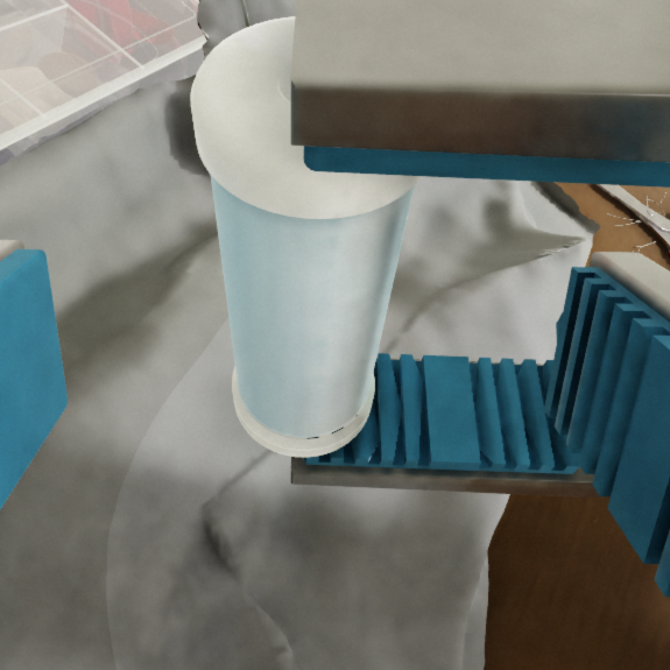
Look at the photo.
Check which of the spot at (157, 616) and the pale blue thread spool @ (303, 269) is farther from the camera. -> The spot at (157, 616) is the more distant one.
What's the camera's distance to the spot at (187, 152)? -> Roughly 0.290 meters from the viewpoint.
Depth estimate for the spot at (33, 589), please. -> The spot at (33, 589) sits about 0.147 meters away.
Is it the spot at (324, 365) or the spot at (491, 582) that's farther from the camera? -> It's the spot at (491, 582).
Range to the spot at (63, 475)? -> Around 0.158 meters.
